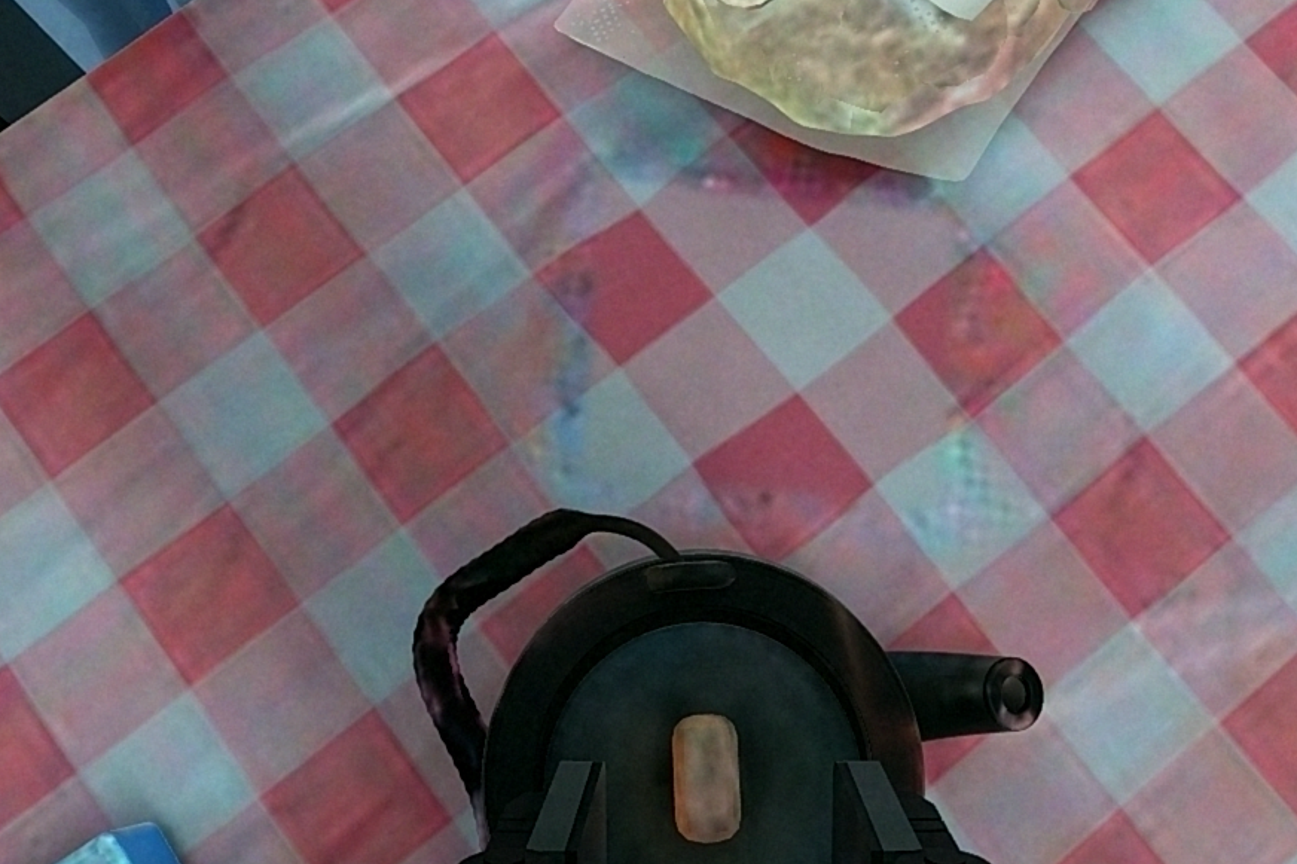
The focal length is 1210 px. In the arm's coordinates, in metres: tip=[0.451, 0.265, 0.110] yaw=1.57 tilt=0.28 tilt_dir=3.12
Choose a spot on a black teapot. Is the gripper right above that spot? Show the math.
Black teapot: at (884, 693)
Where the gripper would land: (716, 822)
Gap right in the image ≈ 0.032 m
Gap up in the image ≈ 0.021 m
Image right, in the arm's axes = (cos(yaw), sin(yaw)) = (cos(1.57), sin(1.57)) = (0.001, 1.000)
Image up, in the arm's axes = (-sin(yaw), cos(yaw)) = (-1.000, 0.001)
Move = gap right × image right + gap up × image up = 0.032 × (0.001, 1.000) + 0.021 × (-1.000, 0.001) = (-0.021, 0.032) m
Target = tip + move = (0.451, 0.265) + (-0.021, 0.032) = (0.430, 0.297) m
Distance to move = √((-0.021)² + 0.032²) = 0.038 m
Lined up (within 0.02 m)? 0.038 ≥ 0.02, so no
